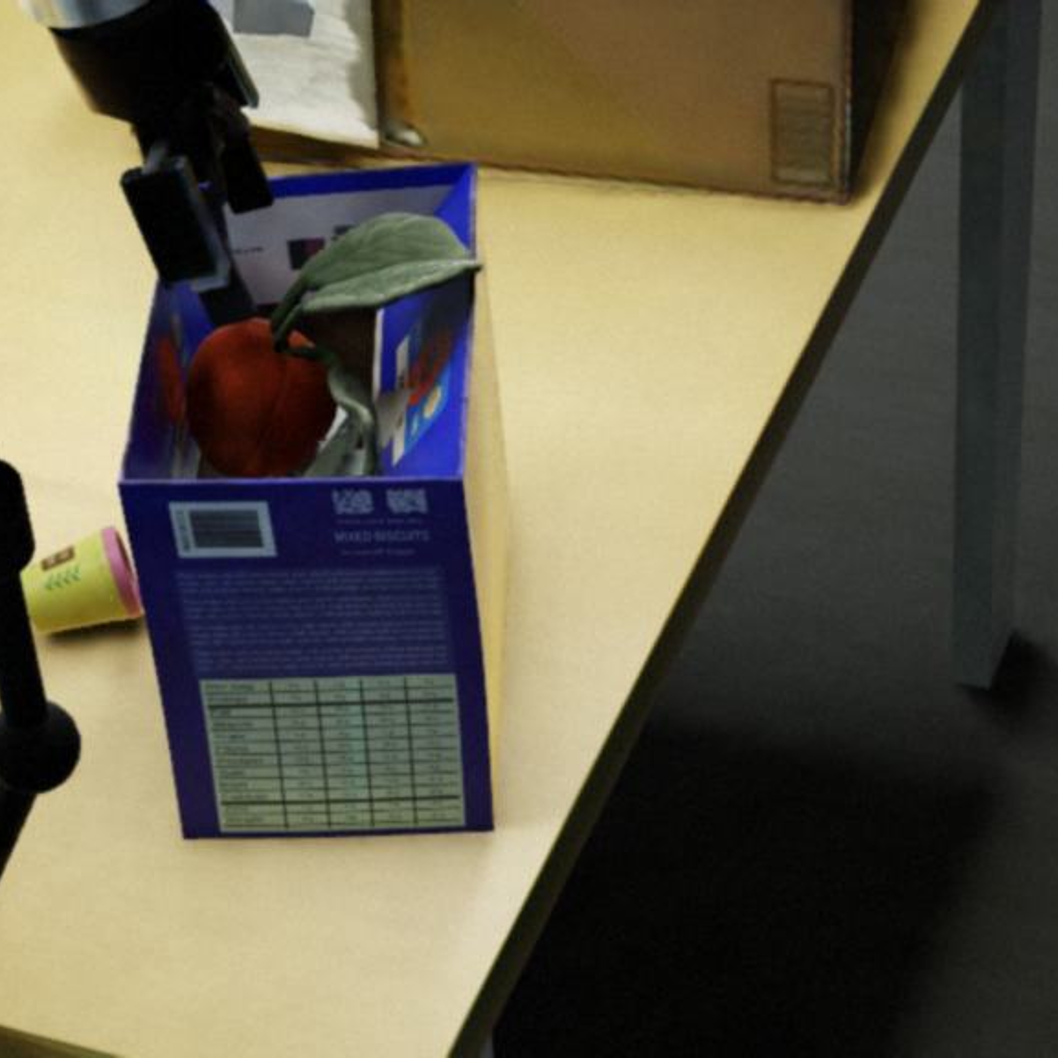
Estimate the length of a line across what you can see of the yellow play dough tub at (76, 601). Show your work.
Actual size: about 4.3 cm
Edges: (57, 551), (82, 626)
Apparent size = sqrt((82 - 57)^2 + (626 - 551)^2) = 79 px
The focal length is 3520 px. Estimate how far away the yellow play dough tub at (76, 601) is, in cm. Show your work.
Distance from the camera = focal length * actual size / apparent size = 3520 * 4.3 / 79 = 191.6 cm
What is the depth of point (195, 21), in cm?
160.7
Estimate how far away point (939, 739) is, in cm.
283.8
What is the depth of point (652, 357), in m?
2.047
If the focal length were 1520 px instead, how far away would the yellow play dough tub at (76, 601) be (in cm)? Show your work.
Distance from the camera = focal length * actual size / apparent size = 1520 * 4.3 / 79 = 82.7 cm
